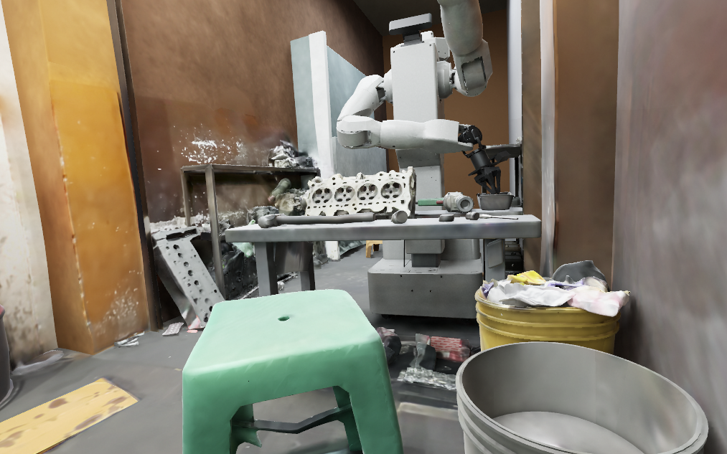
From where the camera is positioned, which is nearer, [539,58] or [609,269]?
[609,269]

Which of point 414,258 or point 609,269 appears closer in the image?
point 609,269

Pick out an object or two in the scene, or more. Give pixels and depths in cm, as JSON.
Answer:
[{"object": "foil wrapper", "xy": [427, 377], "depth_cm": 109.7}, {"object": "sledgehammer", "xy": [276, 219], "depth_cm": 110.6}, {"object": "green plastic stool", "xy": [342, 345], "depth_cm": 50.9}, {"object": "yellow board", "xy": [87, 399], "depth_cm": 116.6}, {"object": "metal rack", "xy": [204, 236], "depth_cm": 188.9}]

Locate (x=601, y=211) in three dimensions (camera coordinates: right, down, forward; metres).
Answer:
(0.556, -0.037, 0.826)

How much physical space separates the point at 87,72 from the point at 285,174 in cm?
147.2

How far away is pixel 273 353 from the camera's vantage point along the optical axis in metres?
0.494

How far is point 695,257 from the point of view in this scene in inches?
18.21

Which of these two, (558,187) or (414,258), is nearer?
(558,187)

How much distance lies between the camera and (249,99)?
242.9 centimetres

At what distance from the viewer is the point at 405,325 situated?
1571mm

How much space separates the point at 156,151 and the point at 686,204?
1980mm

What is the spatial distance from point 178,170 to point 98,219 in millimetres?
511

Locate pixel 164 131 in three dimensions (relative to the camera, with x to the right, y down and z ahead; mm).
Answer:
(-1016, -488, 1803)

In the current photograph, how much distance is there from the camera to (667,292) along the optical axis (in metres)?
0.540

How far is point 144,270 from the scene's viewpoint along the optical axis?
163.5 cm

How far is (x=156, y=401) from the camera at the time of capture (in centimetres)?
114.1

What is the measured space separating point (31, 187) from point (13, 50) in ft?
1.738

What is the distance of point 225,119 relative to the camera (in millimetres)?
2213
